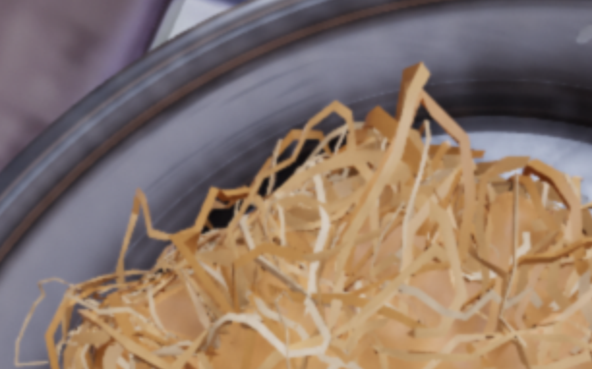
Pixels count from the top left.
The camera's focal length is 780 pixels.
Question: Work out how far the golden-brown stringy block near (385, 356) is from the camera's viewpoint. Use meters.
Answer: 0.081 m from the camera.

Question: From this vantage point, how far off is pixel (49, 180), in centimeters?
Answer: Close to 17.0 cm.

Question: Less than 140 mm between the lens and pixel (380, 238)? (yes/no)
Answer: Yes

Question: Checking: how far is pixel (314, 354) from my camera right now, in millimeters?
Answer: It's about 79 mm away.

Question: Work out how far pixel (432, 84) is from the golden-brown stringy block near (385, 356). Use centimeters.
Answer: Around 15.9 cm.

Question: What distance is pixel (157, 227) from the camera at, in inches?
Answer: It's 9.4 in away.

